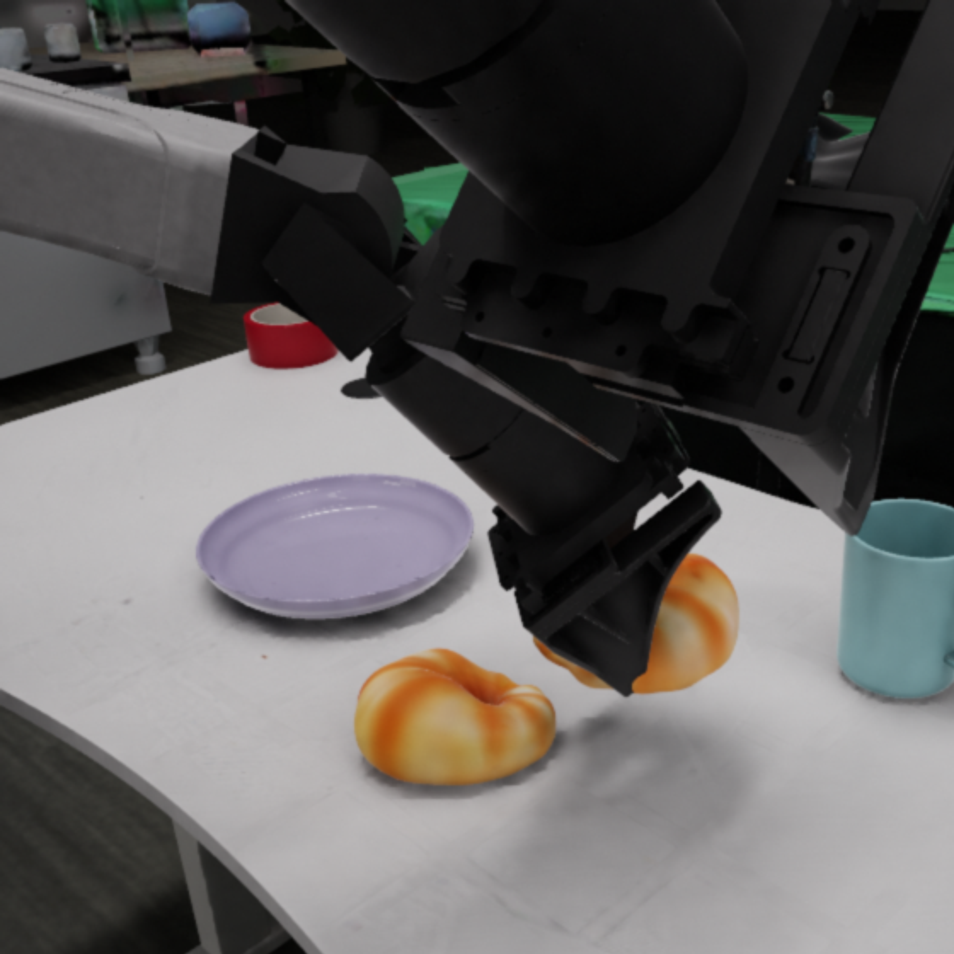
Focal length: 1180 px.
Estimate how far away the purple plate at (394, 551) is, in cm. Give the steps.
Physical size ≈ 19.5 cm
Opposite edges: (196, 545), (468, 545)
Size in the image = 468 - 196 = 272 px
Depth = focal length * physical size / size in the image = 1180 * 19.5 / 272 = 84.6 cm
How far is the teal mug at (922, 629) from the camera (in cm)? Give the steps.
Physical size ≈ 11.7 cm
Opposite edges: (918, 698), (931, 502)
Size in the image = sqrt((931 - 918)^2 + (698 - 502)^2) = 196 px
Depth = focal length * physical size / size in the image = 1180 * 11.7 / 196 = 70.4 cm
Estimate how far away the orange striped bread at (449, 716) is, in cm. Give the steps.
Physical size ≈ 11.1 cm
Opposite edges: (354, 716), (554, 716)
Size in the image = 554 - 354 = 200 px
Depth = focal length * physical size / size in the image = 1180 * 11.1 / 200 = 65.5 cm
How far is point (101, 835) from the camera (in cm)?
164.1
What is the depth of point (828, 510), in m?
0.279
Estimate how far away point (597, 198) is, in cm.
22.5
